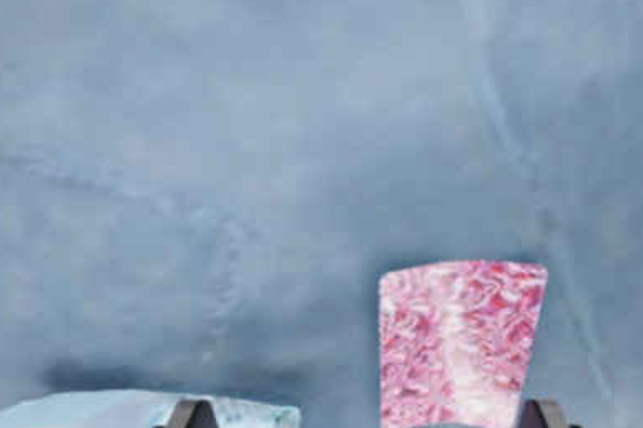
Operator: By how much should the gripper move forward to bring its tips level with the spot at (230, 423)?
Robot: 1.9 cm
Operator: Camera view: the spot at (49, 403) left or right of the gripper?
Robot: Left
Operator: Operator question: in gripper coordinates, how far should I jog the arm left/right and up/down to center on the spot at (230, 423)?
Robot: Left by 5.5 cm, down by 4.4 cm
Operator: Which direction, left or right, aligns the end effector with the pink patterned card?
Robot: Right
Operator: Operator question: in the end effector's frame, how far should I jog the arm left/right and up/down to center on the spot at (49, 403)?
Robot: Left by 12.2 cm, down by 3.2 cm
